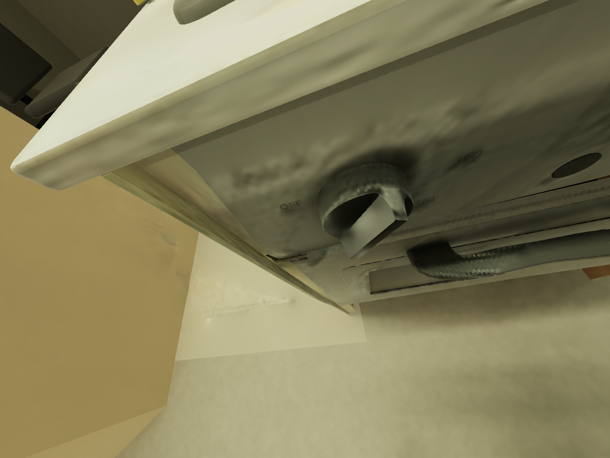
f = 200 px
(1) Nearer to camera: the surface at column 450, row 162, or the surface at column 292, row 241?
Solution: the surface at column 450, row 162
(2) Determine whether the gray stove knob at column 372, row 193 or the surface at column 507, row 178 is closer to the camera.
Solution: the gray stove knob at column 372, row 193
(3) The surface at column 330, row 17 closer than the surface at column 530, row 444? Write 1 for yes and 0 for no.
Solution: 1
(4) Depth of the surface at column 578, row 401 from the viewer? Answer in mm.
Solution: about 425 millimetres
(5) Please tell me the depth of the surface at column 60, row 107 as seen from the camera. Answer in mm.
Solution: about 68 millimetres
